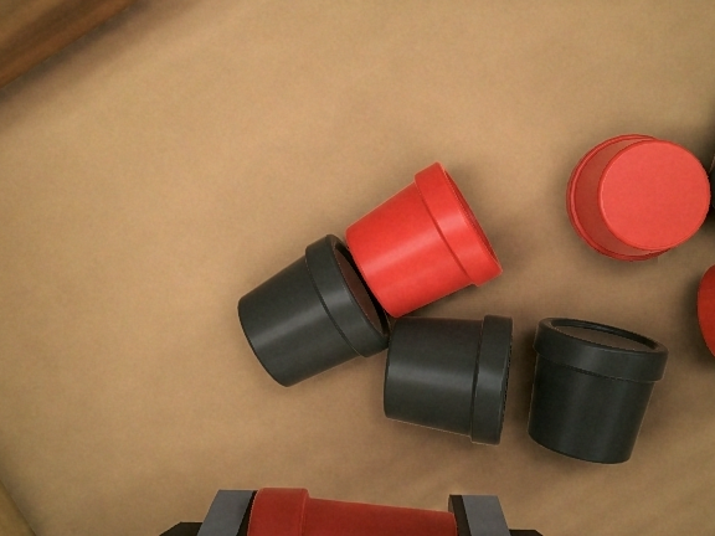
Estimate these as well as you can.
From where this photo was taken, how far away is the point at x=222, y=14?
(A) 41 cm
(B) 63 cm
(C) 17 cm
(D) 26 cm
(D)

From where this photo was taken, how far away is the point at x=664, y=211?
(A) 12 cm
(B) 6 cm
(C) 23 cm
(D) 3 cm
(C)

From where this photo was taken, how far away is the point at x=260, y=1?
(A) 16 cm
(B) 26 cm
(B)

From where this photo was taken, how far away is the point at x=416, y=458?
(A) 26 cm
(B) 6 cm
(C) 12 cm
(A)

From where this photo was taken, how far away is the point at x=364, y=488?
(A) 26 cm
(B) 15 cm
(A)

